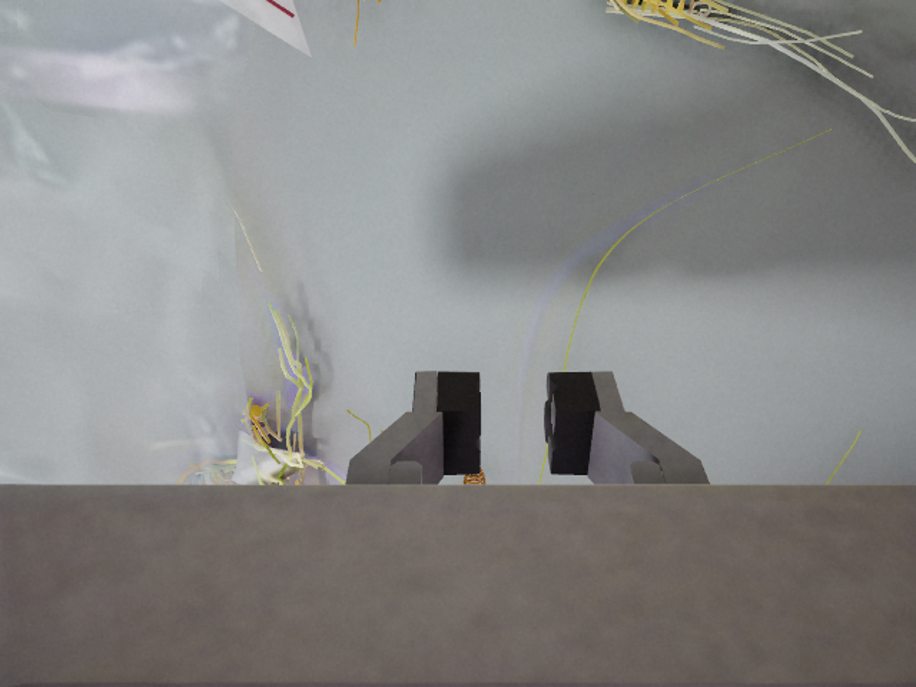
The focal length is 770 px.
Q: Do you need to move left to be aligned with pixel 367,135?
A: Yep
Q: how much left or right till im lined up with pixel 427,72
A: I'd say 20mm to the left.
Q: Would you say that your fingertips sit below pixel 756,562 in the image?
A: Nope.
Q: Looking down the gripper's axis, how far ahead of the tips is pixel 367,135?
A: I'd say 48mm.
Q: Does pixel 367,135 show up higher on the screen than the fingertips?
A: Yep.
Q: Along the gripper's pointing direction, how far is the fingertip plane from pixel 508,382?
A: That'd be 49mm.
